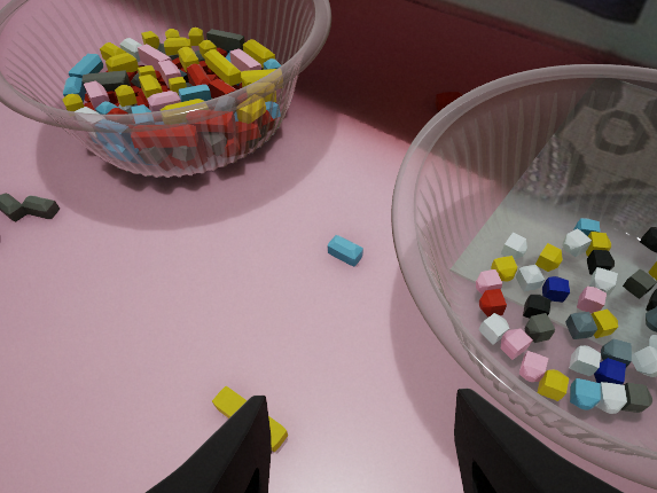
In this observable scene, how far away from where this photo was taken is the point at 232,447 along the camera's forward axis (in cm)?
8.1

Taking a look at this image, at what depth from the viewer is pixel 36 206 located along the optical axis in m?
0.244

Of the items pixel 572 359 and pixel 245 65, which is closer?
pixel 572 359

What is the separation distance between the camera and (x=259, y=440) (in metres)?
0.098

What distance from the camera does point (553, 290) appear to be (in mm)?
198

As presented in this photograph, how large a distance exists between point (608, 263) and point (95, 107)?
25.1cm

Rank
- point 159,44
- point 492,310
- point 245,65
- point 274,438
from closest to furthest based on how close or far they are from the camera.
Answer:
1. point 274,438
2. point 492,310
3. point 245,65
4. point 159,44

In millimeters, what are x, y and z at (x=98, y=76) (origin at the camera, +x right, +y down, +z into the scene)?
(-121, -89, 267)

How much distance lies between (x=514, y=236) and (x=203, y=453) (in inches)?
6.80

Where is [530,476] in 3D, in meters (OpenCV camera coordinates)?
(0.027, 0.031, 0.067)

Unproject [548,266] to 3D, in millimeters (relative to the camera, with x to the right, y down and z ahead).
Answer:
(92, 8, 210)

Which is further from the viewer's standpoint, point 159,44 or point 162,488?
point 159,44

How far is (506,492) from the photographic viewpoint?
0.251 ft

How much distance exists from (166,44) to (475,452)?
0.930ft

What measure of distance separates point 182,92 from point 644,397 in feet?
0.789

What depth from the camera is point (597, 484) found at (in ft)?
0.212

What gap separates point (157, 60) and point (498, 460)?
27.2 cm

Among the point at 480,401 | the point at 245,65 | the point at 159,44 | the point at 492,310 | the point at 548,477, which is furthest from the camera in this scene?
the point at 159,44

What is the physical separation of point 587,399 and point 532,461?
11.9 cm

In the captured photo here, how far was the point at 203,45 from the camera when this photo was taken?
0.296m

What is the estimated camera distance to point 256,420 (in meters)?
0.095

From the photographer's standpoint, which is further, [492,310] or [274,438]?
[492,310]

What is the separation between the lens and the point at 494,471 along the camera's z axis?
0.081 m
